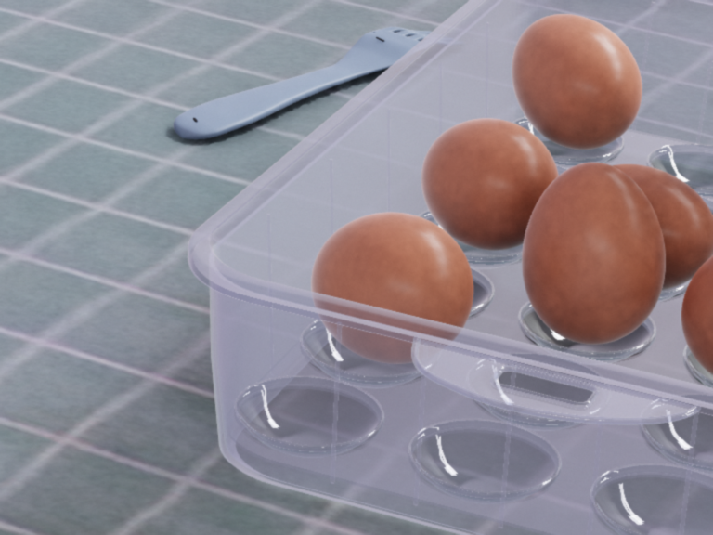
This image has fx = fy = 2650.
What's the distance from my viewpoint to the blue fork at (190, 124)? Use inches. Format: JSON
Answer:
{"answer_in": 37.2}
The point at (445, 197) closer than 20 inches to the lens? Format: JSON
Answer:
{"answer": false}
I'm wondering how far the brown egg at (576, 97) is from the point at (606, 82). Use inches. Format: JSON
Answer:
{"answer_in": 0.5}
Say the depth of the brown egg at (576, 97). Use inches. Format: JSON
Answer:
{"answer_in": 35.9}
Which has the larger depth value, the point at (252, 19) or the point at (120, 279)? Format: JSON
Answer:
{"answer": "point at (252, 19)"}
